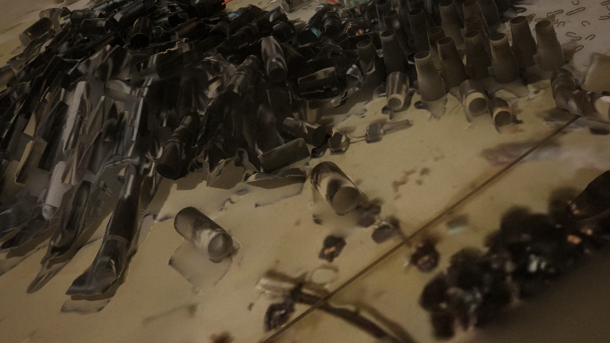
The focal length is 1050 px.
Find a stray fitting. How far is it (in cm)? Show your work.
Position in the image: (195, 230)
Edge pixels: (193, 246), (213, 220)
Size in the image = sqrt((213 - 193)**2 + (246 - 220)**2) = 33 px
True size ~ 2.8 cm
Depth = focal length * true size / size in the image = 1050 * 2.8 / 33 = 89.1 cm
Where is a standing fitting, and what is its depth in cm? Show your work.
Position in the image: (501, 47)
Edge pixels: (491, 35), (508, 83)
Size in the image = sqrt((508 - 491)**2 + (83 - 35)**2) = 51 px
True size ~ 4.9 cm
Depth = focal length * true size / size in the image = 1050 * 4.9 / 51 = 100.9 cm
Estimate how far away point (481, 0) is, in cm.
112.3
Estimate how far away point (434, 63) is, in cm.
107.7
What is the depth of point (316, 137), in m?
1.045
